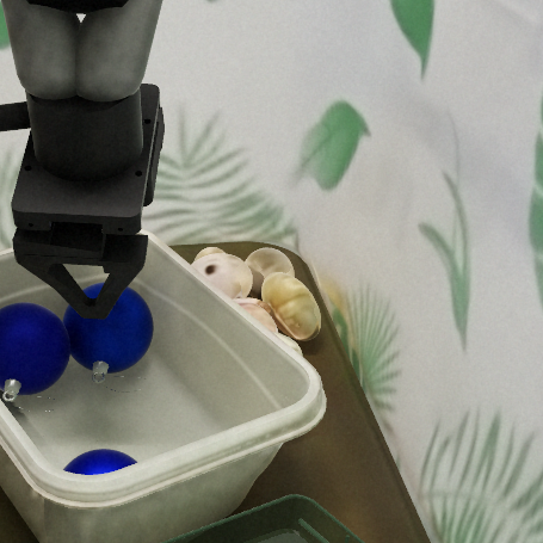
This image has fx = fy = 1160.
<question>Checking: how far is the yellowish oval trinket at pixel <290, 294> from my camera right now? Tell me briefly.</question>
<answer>The camera is 29.4 inches from the yellowish oval trinket at pixel <290, 294>.</answer>
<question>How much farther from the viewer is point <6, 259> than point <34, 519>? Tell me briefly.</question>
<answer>My estimate is 4.7 inches.</answer>
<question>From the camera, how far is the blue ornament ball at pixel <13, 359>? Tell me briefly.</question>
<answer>About 25.8 inches.</answer>
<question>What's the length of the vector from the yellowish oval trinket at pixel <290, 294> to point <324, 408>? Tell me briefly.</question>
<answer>The distance is about 6.3 inches.</answer>
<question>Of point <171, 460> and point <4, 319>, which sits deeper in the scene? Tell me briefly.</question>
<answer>Point <4, 319> is the farther one.</answer>
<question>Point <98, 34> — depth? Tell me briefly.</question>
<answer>21.2 inches or so.</answer>
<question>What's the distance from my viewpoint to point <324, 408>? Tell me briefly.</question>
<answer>23.5 inches, roughly.</answer>
